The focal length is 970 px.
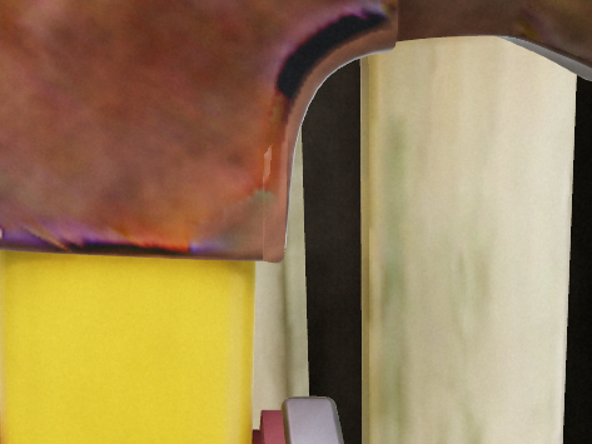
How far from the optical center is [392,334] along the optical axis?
0.172 metres

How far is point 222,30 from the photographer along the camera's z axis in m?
0.081

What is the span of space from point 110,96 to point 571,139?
0.107 meters

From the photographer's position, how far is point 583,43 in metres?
0.089

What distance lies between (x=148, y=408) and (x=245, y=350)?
0.011m

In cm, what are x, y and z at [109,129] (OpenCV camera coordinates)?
(-1.6, -0.8, 8.2)

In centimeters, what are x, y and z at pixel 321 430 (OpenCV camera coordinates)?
(0.2, 2.0, 9.6)

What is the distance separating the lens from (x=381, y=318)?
0.171 m

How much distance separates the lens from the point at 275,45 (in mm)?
82

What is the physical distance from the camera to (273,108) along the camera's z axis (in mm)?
83

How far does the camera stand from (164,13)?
0.080 meters

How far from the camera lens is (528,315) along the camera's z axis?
0.568ft

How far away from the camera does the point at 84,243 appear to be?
3.31 inches

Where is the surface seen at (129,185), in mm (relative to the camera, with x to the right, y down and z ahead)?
(-14, -3, 83)
